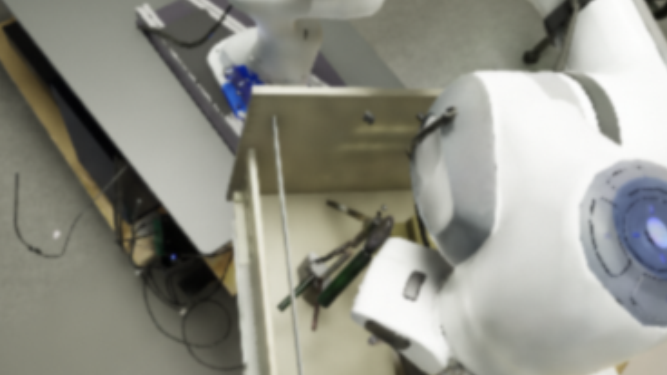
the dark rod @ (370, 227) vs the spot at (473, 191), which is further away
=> dark rod @ (370, 227)
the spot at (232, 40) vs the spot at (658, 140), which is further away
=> spot at (232, 40)
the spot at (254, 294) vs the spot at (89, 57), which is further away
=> spot at (89, 57)
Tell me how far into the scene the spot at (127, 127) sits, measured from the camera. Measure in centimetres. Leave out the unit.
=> 110.1
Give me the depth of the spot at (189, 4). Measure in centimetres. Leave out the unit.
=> 121.4
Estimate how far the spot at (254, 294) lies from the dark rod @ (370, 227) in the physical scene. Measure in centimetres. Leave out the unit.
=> 18.8
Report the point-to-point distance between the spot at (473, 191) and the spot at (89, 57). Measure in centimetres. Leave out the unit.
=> 105.0
